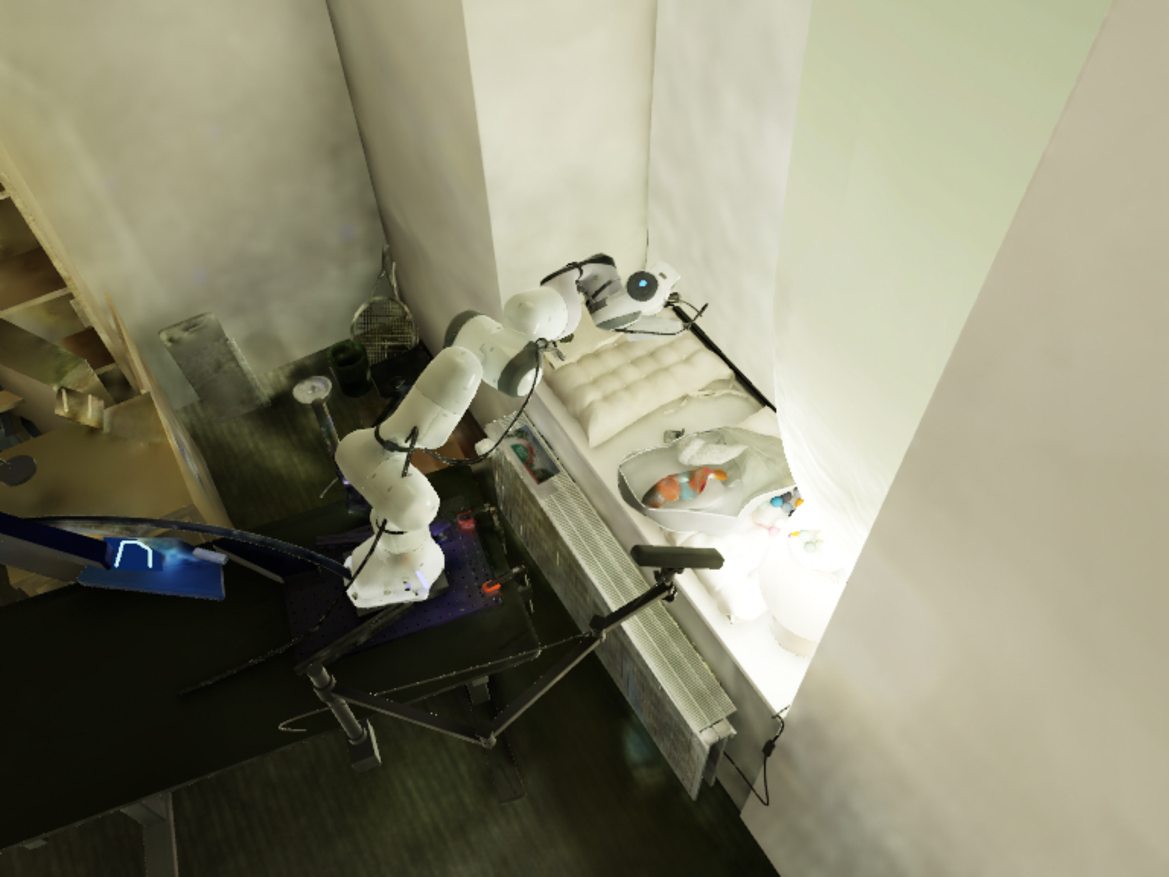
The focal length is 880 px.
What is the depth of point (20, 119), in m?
2.38
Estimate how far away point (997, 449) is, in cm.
95.9
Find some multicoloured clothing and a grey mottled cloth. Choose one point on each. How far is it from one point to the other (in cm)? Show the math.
Multicoloured clothing: at (662, 494), depth ≈ 201.5 cm
Grey mottled cloth: at (694, 448), depth ≈ 206.0 cm
Offset across the image ≈ 13.0 cm
Depth offset = 206.0 - 201.5 = 4.5 cm
Straight-line distance = √(offset across the image² + depth offset²) = √(13.0² + 4.5²) = 13.8 cm
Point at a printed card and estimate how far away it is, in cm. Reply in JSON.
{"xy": [527, 452], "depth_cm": 248.6}
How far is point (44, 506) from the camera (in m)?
2.17
